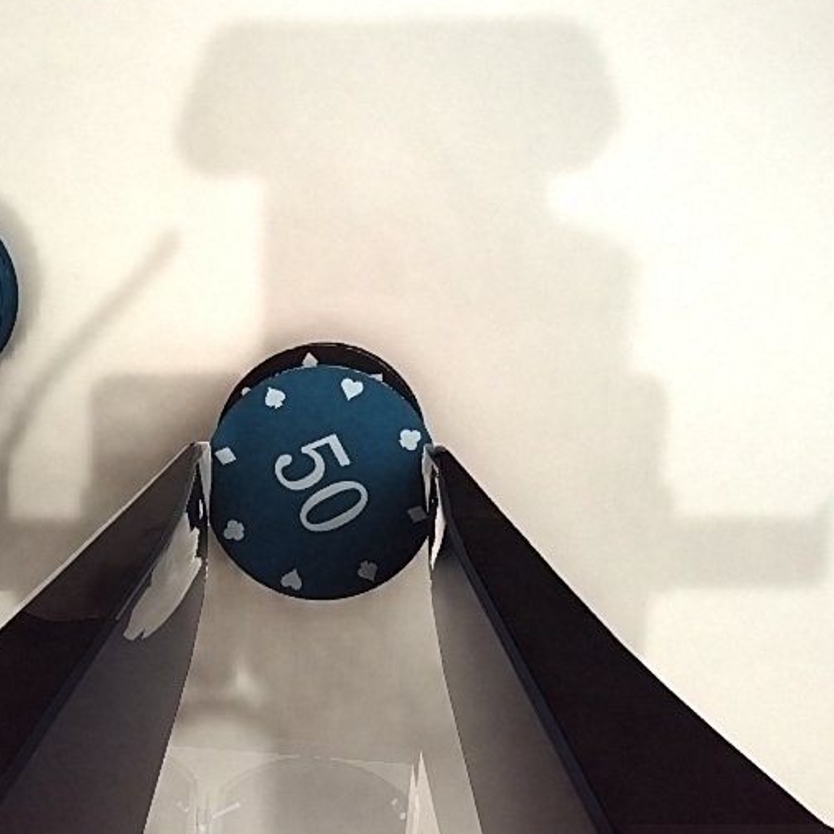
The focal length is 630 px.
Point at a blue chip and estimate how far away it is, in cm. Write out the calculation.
Pixel: (340, 503)
Edges: (321, 364), (321, 599)
Size in the image = 599 - 364 = 235 px
Physical size ≈ 3.9 cm
Distance from the camera = focal length · physical size / size in the image = 630 · 3.9 / 235 = 10.5 cm
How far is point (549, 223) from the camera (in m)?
0.123
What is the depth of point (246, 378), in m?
0.115
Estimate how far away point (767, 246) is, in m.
0.123
